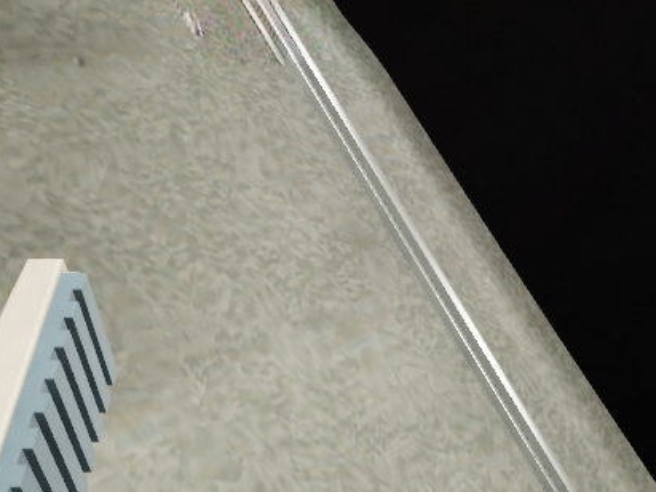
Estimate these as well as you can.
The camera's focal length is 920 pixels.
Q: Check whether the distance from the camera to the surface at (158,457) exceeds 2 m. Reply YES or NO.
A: NO.
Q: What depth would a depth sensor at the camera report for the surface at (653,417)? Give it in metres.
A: 1.53 m.
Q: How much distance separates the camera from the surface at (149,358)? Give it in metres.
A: 1.13 m.
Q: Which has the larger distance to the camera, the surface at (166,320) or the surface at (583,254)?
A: The surface at (583,254).
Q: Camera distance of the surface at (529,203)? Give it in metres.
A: 1.59 m.
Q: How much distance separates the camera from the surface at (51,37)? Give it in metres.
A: 1.31 m.
